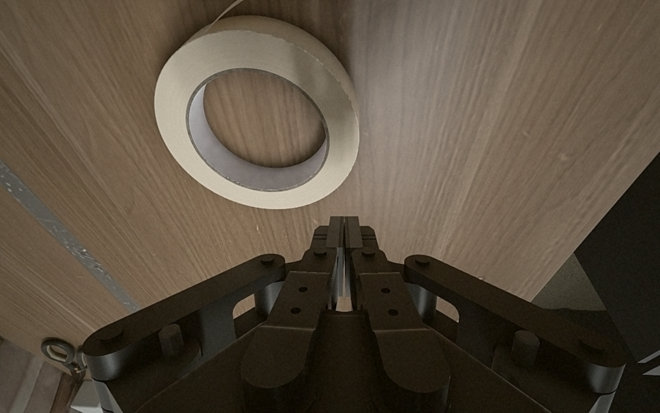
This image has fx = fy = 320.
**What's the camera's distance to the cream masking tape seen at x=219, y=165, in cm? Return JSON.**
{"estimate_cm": 21.0}

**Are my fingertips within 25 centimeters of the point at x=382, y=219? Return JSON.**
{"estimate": true}

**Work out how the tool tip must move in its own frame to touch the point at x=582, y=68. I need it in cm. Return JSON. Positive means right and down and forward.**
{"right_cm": 12.6, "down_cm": -7.9, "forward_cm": 5.1}

